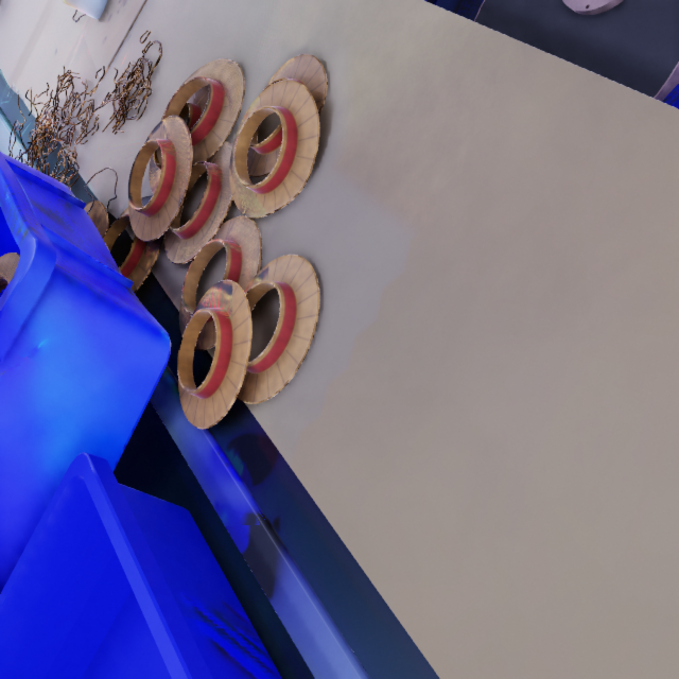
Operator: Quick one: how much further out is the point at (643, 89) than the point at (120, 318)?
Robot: The gap is 0.51 m.
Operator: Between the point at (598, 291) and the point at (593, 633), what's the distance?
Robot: Somewhere around 0.21 m.
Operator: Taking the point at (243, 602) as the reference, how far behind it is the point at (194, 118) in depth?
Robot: About 0.30 m further away.
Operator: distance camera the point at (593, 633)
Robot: It's 0.66 m away.
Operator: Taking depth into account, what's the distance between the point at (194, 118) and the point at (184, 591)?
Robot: It comes to 0.55 m.
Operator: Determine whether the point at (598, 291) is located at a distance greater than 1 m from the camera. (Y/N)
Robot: N.
